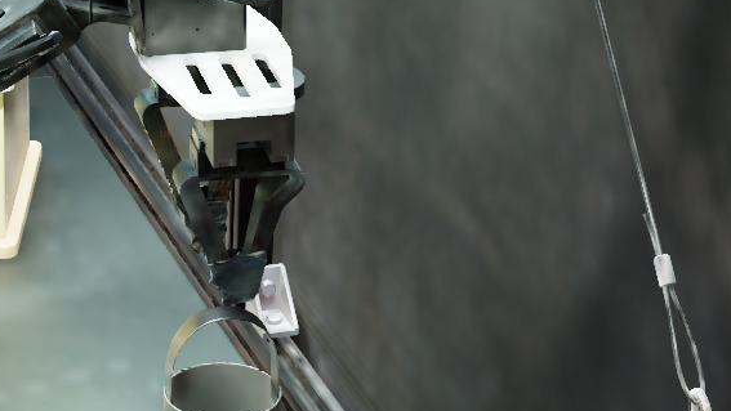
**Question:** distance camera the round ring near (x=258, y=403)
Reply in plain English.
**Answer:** I'd say 104.7 centimetres.

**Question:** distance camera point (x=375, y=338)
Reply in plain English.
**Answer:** I'd say 100.2 centimetres.

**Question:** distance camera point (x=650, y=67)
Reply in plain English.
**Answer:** I'd say 72.8 centimetres.

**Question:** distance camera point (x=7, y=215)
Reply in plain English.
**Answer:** I'd say 121.5 centimetres.

